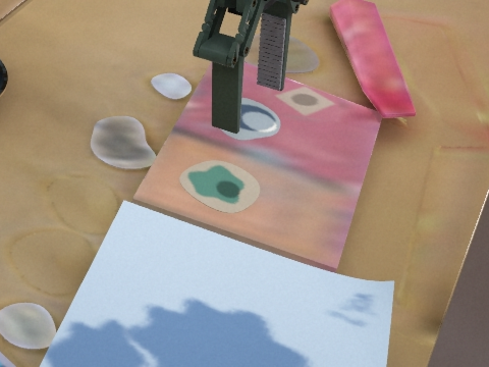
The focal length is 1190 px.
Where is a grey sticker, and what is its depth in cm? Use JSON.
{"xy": [128, 152], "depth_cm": 96.5}
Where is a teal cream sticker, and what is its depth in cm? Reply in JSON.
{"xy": [218, 181], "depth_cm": 93.7}
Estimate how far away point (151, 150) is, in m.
0.975
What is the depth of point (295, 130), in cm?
102.3
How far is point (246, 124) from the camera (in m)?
1.006
